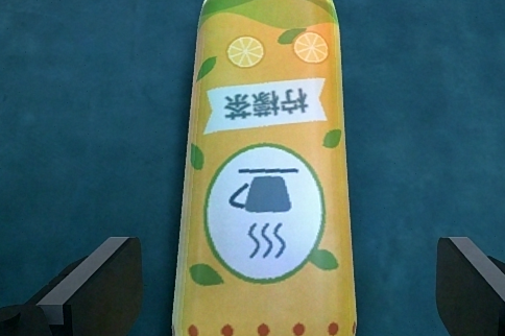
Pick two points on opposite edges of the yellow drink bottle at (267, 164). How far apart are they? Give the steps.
Real size ≈ 5.7 cm
Edge pixels: (185, 164), (346, 164)
Size in the image = 346 - 185 = 161 px
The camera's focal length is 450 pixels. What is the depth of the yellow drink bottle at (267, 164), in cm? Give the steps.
Distance = focal length * real size / size in the image = 450 * 5.7 / 161 = 15.9 cm
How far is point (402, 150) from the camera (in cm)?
22.2
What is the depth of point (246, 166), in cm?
15.4
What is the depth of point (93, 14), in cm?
24.9
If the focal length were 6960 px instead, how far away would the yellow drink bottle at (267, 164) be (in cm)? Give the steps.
Distance = focal length * real size / size in the image = 6960 * 5.7 / 161 = 246.4 cm
